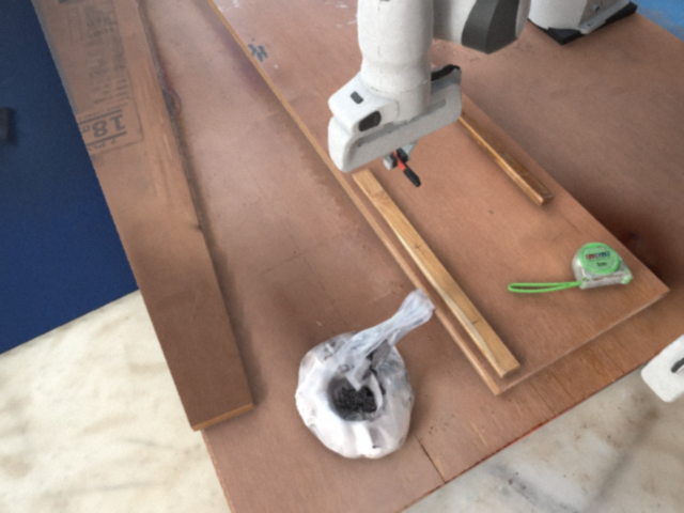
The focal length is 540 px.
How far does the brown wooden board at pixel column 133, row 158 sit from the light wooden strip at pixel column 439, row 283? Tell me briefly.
Around 65.2 cm, point to point.
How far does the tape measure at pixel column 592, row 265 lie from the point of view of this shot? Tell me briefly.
Maybe 78.4 cm.
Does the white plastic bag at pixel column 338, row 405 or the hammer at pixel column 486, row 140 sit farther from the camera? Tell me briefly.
It would be the hammer.
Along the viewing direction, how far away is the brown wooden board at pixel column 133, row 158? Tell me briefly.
106.2 cm.
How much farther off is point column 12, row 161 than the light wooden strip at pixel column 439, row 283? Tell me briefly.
Point column 12, row 161 sits 43.3 cm further back.
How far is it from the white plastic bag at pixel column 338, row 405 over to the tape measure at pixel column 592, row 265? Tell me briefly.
I'd say 41.7 cm.
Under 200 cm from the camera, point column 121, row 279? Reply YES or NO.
YES
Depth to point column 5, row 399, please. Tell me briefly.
I'd estimate 92.8 cm.
